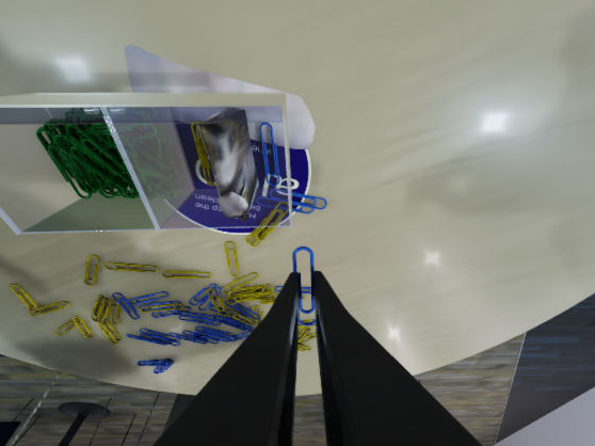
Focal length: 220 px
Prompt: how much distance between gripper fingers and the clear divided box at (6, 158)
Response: 18.7 cm

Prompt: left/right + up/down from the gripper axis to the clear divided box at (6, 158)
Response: 17.2 cm left, 4.7 cm up

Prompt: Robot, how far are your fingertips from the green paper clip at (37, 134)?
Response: 18.8 cm

